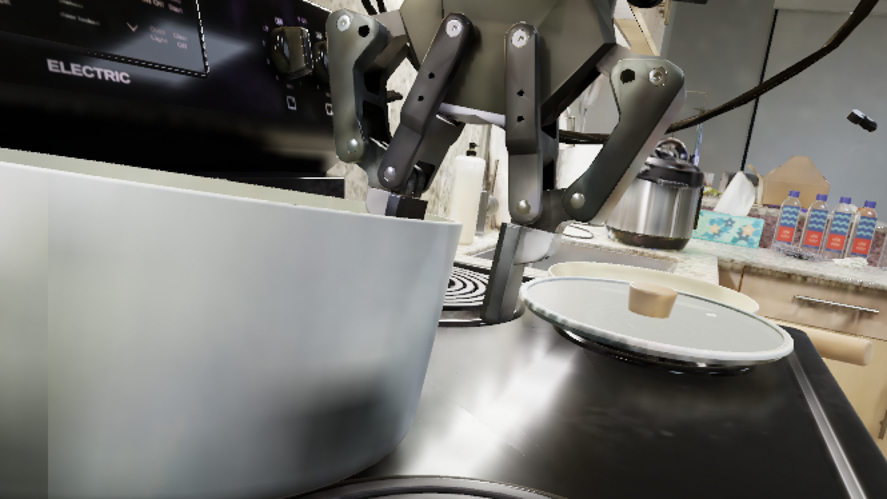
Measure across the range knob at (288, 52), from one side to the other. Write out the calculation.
Physical size ≈ 4.0 cm
Opposite edges: (271, 55), (310, 49)
Size in pixels = √((310 - 271)² + (55 - 49)²) = 39 px
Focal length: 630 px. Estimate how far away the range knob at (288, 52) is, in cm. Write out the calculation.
Depth = focal length · physical size / size in pixels = 630 · 4.0 / 39 = 64.6 cm
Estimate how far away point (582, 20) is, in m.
0.213
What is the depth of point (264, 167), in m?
0.702
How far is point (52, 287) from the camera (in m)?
0.170
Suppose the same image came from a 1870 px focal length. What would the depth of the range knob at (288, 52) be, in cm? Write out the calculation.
Depth = focal length · physical size / size in pixels = 1870 · 4.0 / 39 = 191.8 cm
